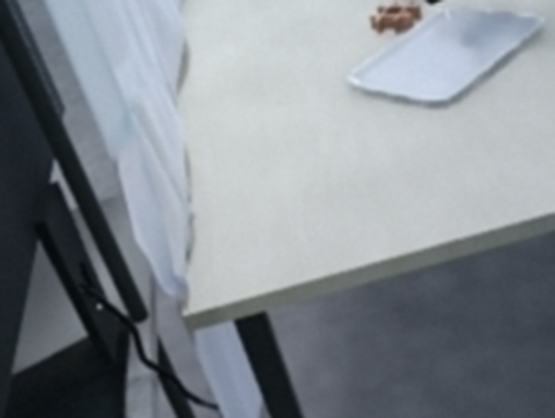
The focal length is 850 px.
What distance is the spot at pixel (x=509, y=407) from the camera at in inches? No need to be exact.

66 inches.

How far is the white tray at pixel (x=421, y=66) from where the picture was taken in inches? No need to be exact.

Around 50 inches.

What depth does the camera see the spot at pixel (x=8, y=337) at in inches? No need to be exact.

About 26 inches.

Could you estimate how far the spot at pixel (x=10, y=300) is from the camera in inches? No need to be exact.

Looks like 27 inches.

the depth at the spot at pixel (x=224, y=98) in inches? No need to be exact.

Depth: 54 inches.

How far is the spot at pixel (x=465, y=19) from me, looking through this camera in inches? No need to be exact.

54 inches or so.

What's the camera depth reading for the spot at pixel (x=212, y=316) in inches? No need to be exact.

Roughly 38 inches from the viewpoint.

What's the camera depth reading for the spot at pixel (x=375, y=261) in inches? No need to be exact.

It's about 37 inches away.

